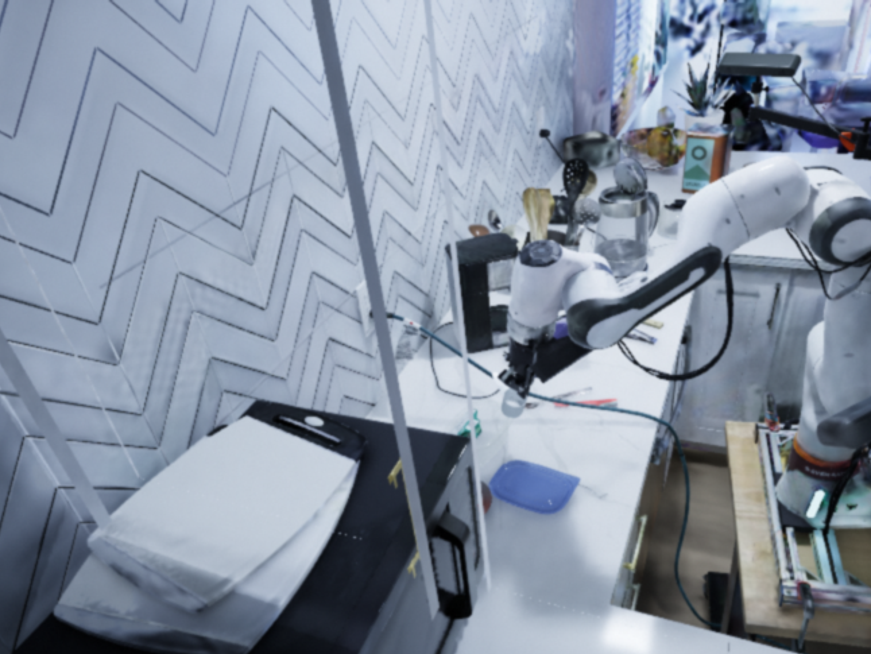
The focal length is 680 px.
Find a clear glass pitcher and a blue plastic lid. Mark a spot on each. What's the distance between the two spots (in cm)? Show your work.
Clear glass pitcher: at (626, 252), depth ~ 191.4 cm
Blue plastic lid: at (526, 483), depth ~ 134.2 cm
Difference in the image plane ~ 65.7 cm
Depth difference = 191.4 - 134.2 = 57.2 cm
Straight-line distance = sqrt(difference in the image plane**2 + depth difference**2) = sqrt(65.7**2 + 57.2**2) = 87.1 cm
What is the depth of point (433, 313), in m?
1.833
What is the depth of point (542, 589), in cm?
114.8
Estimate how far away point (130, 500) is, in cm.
89.4
